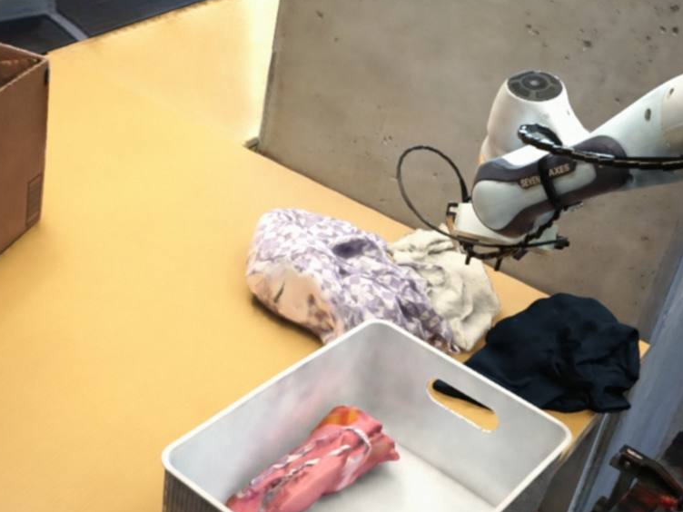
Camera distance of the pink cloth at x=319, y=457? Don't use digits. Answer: one hundred thirty-three centimetres
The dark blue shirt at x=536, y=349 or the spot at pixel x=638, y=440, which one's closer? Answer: the dark blue shirt at x=536, y=349
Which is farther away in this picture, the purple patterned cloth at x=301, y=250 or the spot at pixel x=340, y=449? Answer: the purple patterned cloth at x=301, y=250
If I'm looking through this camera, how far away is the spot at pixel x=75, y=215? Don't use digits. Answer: one hundred eighty centimetres
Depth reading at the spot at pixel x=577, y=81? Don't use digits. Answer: one hundred sixty-eight centimetres
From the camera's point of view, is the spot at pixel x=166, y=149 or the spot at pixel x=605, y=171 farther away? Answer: the spot at pixel x=166, y=149
